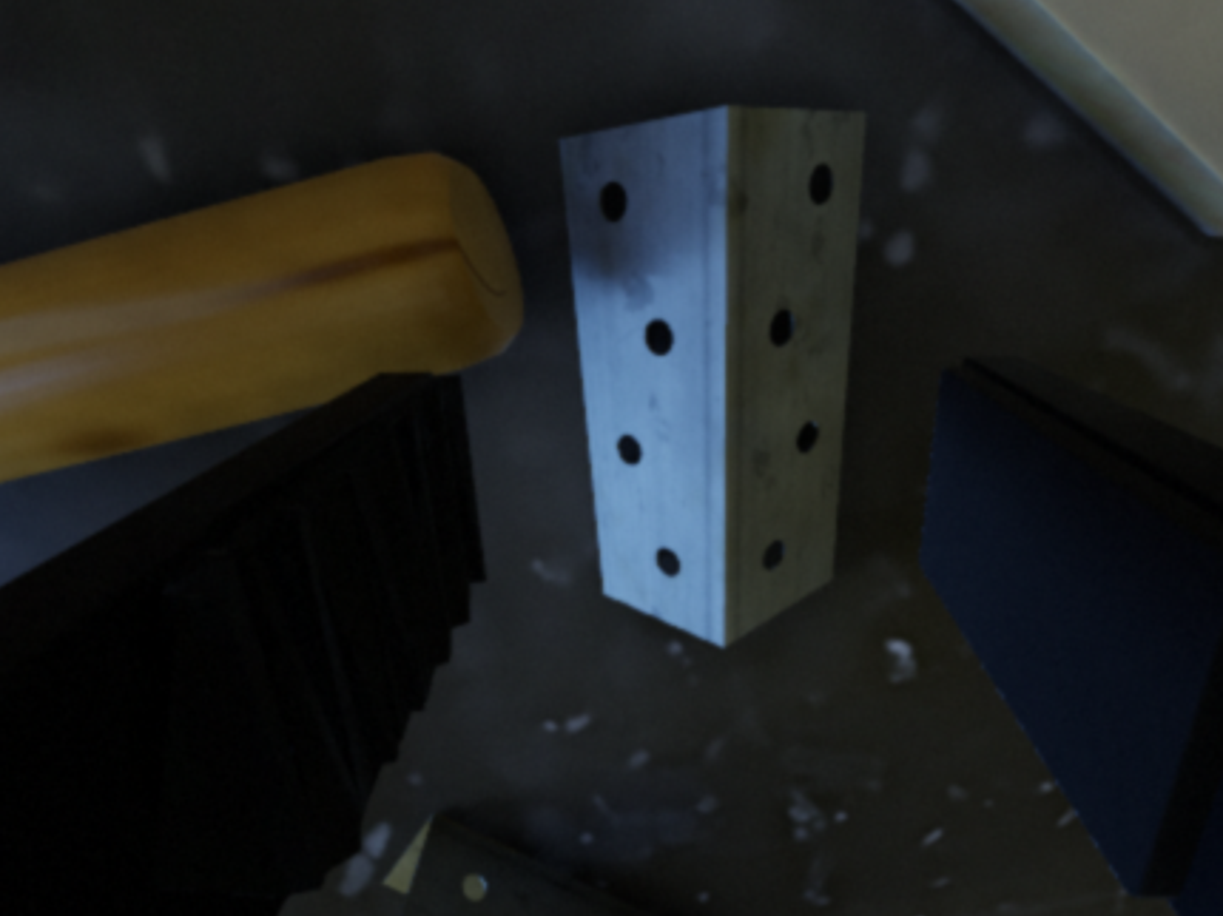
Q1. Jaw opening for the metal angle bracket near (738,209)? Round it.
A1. 2 in.

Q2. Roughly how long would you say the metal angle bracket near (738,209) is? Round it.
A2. 3 in.

